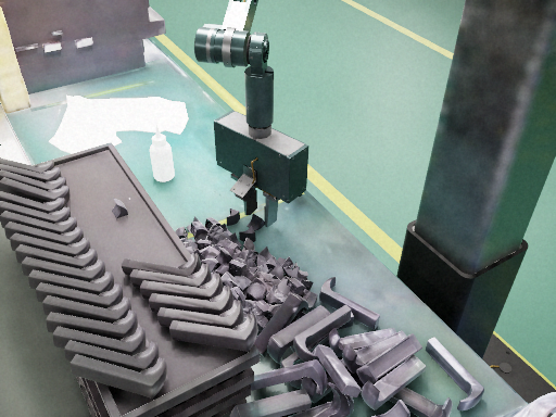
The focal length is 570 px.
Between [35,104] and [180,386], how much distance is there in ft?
2.872

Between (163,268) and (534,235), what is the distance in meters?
1.763

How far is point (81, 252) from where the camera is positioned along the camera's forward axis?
0.727 m

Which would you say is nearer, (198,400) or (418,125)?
(198,400)

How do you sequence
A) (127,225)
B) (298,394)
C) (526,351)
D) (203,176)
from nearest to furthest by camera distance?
1. (298,394)
2. (127,225)
3. (203,176)
4. (526,351)

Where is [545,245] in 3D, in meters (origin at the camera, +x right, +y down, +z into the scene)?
(0.961, 0.134, 2.051)

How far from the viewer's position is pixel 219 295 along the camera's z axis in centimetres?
66.5

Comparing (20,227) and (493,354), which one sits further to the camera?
(493,354)

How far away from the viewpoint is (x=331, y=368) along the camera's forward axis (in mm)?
682

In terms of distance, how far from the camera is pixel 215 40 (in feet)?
2.453

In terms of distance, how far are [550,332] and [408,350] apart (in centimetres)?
124.4

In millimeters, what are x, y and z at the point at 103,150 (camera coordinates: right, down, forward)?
(-285, -95, 935)

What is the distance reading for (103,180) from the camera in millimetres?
876

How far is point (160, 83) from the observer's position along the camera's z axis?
132.9 cm

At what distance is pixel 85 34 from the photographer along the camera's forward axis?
1.270 meters

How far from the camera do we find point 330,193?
2.263 metres

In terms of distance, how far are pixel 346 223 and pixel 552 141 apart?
140.5cm
